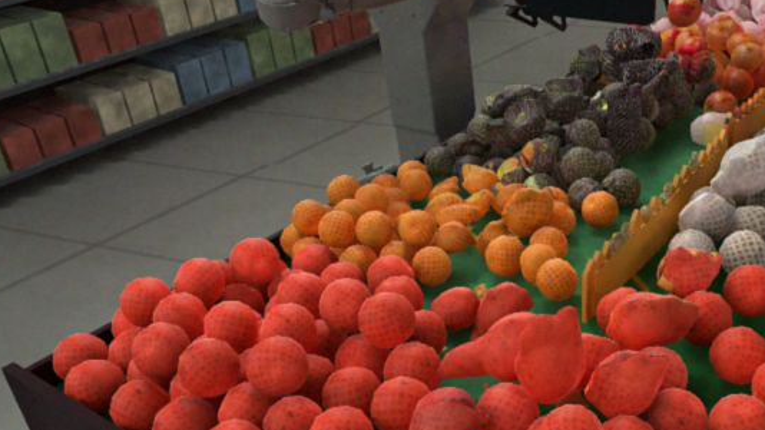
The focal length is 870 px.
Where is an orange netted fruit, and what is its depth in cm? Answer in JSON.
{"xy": [515, 214], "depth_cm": 153.9}
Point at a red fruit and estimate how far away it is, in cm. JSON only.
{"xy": [433, 424], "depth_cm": 106.0}
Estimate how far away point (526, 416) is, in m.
1.108
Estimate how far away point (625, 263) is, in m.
1.435
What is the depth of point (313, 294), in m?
1.327
